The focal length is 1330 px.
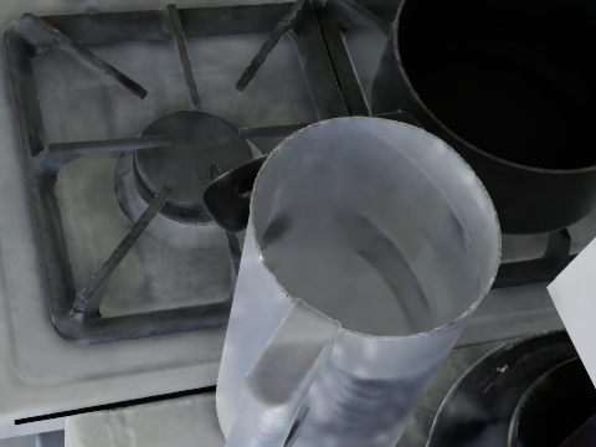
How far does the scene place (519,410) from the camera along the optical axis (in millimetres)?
727

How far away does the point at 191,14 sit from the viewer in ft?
3.202

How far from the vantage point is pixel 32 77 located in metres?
0.923

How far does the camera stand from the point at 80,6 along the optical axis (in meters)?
0.970

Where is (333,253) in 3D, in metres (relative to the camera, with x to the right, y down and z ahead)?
(0.021, 0.018, 0.782)

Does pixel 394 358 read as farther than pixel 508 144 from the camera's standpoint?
No

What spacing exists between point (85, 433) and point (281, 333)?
0.223 meters

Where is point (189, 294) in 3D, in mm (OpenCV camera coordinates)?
(-72, 48, 883)

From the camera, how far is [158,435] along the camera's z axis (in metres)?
0.787

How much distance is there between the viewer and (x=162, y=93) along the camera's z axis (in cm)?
97.7

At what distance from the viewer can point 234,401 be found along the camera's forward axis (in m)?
0.745

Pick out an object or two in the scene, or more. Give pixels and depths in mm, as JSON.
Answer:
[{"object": "pitcher", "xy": [356, 248], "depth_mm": 775}, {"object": "burner grate", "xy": [20, 45], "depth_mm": 930}]

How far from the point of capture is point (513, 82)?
3.156ft

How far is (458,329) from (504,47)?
38.3cm

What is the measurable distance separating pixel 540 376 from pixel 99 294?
0.273 meters

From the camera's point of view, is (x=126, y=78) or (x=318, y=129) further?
(x=126, y=78)

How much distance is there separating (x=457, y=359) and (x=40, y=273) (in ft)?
0.888

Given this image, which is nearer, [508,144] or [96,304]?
[96,304]
